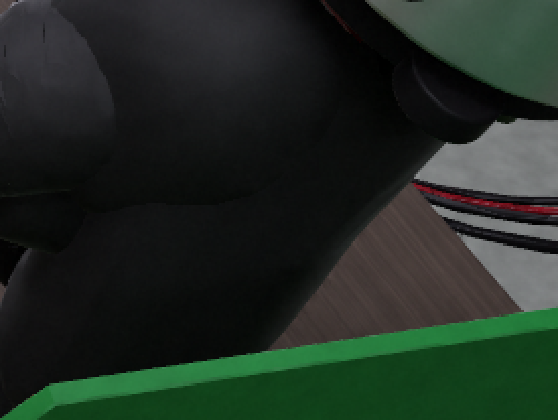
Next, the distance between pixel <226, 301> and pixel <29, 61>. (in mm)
about 50 mm
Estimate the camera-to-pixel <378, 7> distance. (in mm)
about 390 mm
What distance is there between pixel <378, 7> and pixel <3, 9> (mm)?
about 452 mm
